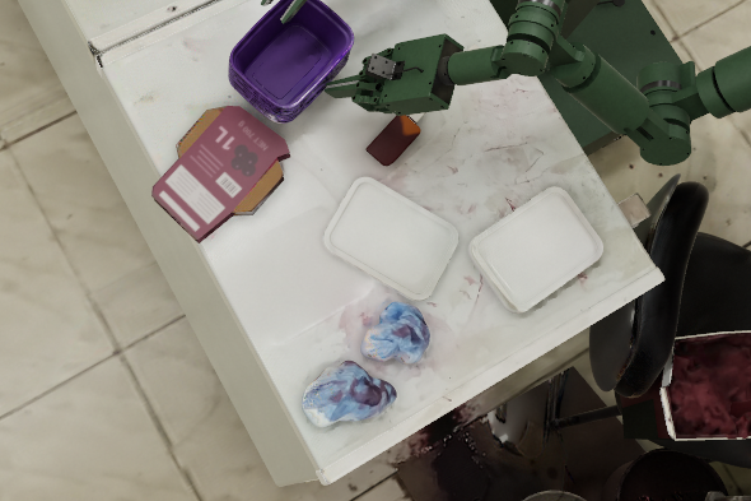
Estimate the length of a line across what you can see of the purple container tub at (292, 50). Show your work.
True span ≈ 17.0 cm
Edge pixels: (252, 89), (332, 9)
Apparent span = √((332 - 252)² + (89 - 9)²) = 113 px
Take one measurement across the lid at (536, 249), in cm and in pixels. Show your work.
True span ≈ 13.0 cm
Edge pixels: (511, 212), (562, 285)
Apparent span = √((562 - 511)² + (285 - 212)²) = 89 px
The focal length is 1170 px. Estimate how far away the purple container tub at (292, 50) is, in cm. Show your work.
Depth = focal length · true span / apparent span = 1170 · 17.0 / 113 = 176.0 cm
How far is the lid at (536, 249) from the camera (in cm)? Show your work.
Depth = focal length · true span / apparent span = 1170 · 13.0 / 89 = 170.9 cm
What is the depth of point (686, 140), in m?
1.57
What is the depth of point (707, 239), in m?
2.33
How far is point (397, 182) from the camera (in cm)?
176.2
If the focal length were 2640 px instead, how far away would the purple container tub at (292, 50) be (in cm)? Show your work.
Depth = focal length · true span / apparent span = 2640 · 17.0 / 113 = 397.2 cm
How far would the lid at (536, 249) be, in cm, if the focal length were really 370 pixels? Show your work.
Depth = focal length · true span / apparent span = 370 · 13.0 / 89 = 54.0 cm
